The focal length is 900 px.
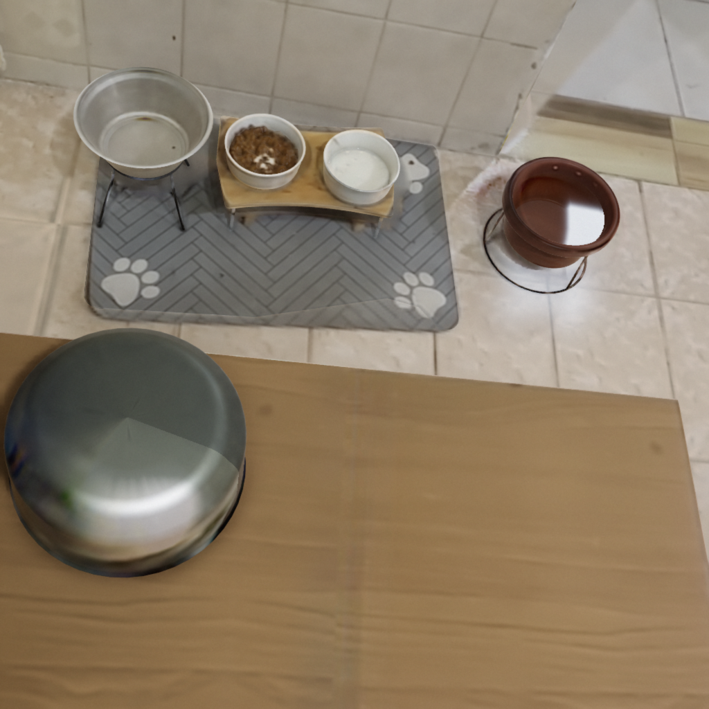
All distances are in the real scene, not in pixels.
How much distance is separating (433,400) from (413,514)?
0.07 meters

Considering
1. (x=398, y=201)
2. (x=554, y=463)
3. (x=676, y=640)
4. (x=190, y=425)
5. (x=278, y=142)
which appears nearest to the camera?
(x=190, y=425)

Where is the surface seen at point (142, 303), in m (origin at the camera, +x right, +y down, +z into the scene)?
(-0.327, -0.079, 1.388)

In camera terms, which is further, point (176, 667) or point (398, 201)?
point (398, 201)

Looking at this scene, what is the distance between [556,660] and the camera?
1.559ft

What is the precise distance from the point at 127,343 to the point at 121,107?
3.433ft

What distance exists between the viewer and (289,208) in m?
1.53

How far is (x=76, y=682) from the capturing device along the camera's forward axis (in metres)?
0.43

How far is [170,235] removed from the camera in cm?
145.7

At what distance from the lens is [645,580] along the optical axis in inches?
19.95

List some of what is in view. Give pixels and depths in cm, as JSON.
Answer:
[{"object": "white pet bowl", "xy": [367, 161], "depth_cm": 150.1}, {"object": "wire bowl holder", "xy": [585, 265], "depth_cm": 159.5}, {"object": "steel pet bowl", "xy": [157, 127], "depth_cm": 141.4}, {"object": "brown clay water bowl", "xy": [574, 201], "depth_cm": 151.5}, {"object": "round metal container", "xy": [149, 441], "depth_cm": 42.5}]

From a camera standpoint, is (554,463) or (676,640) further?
(554,463)

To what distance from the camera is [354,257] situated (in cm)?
150.6

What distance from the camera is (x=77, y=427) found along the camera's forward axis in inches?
16.60

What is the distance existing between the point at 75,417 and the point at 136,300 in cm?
99.2

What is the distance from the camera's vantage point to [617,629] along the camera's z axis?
19.29 inches

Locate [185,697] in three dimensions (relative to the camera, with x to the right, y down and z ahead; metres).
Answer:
(-0.081, 0.165, 0.432)

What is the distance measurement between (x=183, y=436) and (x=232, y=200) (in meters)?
1.04
